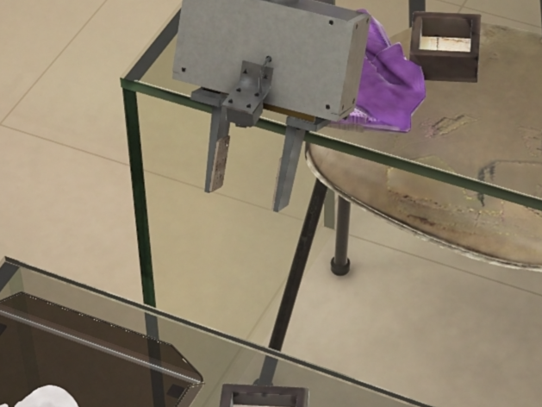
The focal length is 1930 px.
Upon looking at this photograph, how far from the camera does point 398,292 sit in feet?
9.648

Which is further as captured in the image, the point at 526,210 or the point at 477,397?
the point at 477,397

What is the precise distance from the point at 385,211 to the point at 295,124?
34.82 inches

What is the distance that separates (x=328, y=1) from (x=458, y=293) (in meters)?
0.835

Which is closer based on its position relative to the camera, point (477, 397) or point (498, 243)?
point (498, 243)

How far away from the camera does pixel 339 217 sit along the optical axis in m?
2.847

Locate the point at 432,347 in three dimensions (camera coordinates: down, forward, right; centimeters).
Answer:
(21.4, 285.9, 24.0)

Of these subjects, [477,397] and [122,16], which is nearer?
[477,397]

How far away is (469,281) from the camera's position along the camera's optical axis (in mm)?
2953

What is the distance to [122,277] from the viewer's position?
298.3 centimetres

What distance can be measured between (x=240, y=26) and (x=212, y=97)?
0.068m

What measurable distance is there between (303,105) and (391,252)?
1.465m

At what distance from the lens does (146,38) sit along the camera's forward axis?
3.398 metres

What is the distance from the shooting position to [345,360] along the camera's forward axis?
284.8 centimetres

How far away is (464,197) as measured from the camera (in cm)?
242.2

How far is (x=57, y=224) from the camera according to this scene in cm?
307.1

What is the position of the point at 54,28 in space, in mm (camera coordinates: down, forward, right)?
(-312, 3427, -385)

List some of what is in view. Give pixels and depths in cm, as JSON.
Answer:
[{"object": "dark box", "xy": [454, 48], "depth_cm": 217.4}]
